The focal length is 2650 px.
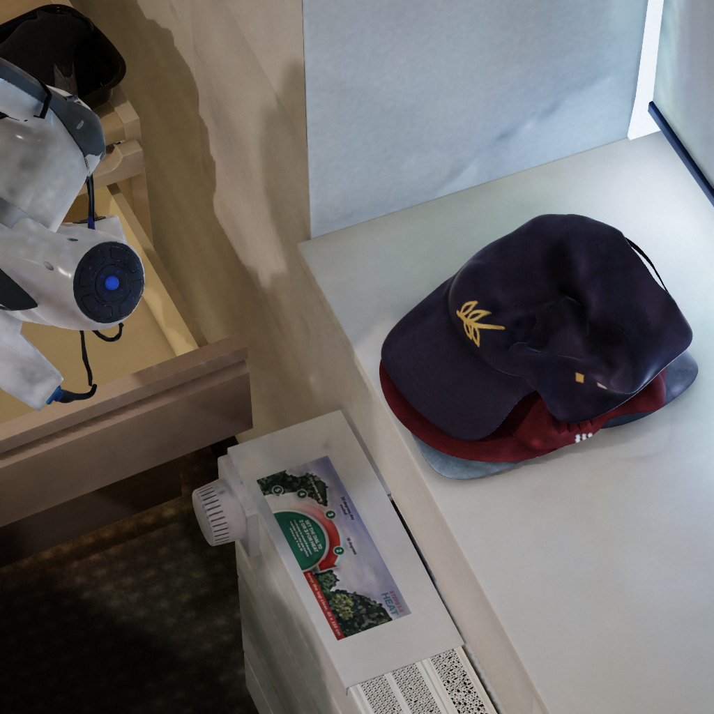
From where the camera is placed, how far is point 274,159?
2.632 m

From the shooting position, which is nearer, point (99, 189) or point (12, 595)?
point (99, 189)

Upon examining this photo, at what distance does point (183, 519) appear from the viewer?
3.343m

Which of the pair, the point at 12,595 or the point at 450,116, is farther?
the point at 12,595

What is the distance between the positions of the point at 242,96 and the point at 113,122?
0.158 metres

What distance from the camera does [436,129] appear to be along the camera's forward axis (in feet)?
8.366

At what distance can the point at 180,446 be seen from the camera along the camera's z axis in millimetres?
2724

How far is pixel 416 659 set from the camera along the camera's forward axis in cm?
249.0

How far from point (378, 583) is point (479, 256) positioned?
33.9 centimetres

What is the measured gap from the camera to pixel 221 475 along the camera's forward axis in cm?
265.4

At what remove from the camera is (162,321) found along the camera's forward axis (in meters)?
2.800

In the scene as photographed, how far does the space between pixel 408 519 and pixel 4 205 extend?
593 millimetres

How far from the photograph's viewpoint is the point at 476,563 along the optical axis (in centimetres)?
235.5

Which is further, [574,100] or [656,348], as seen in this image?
[574,100]

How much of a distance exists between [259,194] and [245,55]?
0.188 meters

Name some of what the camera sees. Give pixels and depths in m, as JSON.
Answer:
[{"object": "dark blue cap", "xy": [570, 288], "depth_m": 2.356}]

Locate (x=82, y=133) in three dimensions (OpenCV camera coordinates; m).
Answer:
(-0.228, -0.186, 2.209)

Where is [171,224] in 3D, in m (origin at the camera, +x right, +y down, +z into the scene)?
(-0.227, -0.162, 3.241)
